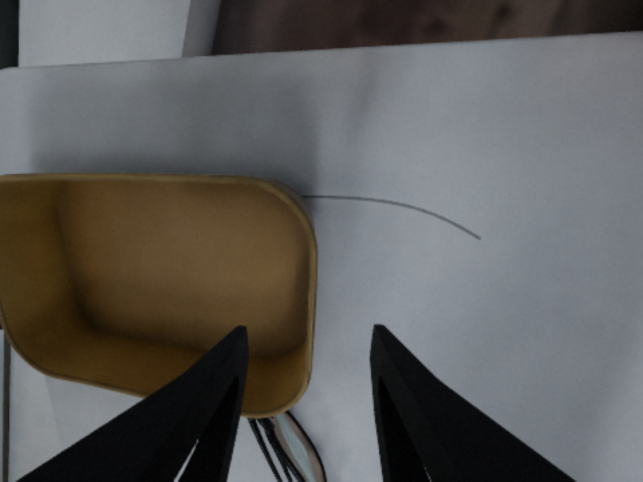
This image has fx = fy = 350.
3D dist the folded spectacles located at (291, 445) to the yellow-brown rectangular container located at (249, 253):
11 cm.
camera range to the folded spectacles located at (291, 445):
19 cm.
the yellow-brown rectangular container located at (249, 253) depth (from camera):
18 cm.
